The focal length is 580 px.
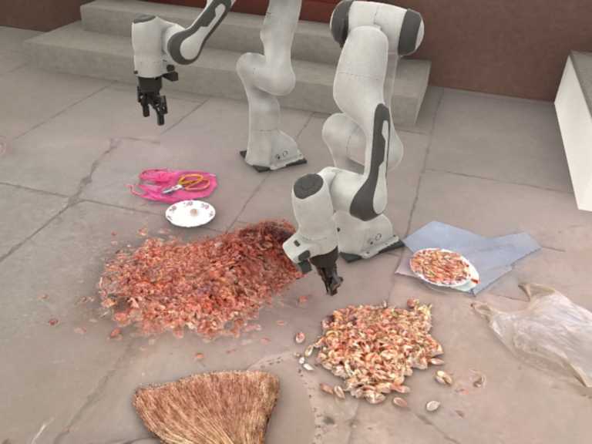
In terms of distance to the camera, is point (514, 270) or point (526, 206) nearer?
point (514, 270)

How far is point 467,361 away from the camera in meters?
1.380

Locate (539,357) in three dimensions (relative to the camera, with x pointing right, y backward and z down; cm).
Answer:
(58.8, -140.4, 32.7)

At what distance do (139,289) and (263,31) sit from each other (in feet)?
3.225

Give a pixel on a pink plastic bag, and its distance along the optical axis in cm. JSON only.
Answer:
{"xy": [172, 179], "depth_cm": 203.0}

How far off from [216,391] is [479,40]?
2332 mm

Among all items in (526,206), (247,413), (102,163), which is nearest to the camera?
(247,413)

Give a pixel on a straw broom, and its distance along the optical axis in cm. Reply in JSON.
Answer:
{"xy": [188, 408], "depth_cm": 118.4}

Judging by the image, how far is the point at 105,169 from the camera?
2103mm

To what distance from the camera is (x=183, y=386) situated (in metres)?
1.233

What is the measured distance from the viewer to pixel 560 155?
7.831 feet

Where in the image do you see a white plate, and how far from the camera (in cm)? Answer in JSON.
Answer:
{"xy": [181, 217], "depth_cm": 184.7}

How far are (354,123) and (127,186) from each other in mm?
827

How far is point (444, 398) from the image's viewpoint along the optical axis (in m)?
1.284

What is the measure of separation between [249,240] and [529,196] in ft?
3.461

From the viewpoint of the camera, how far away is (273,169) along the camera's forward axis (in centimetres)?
215.8

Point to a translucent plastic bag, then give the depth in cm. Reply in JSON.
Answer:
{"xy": [549, 334], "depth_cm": 136.3}

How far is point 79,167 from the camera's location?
210.9cm

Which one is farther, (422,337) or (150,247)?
(150,247)

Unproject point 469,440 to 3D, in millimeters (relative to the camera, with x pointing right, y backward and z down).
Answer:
(357, -1193, 449)

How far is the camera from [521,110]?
2.798 meters
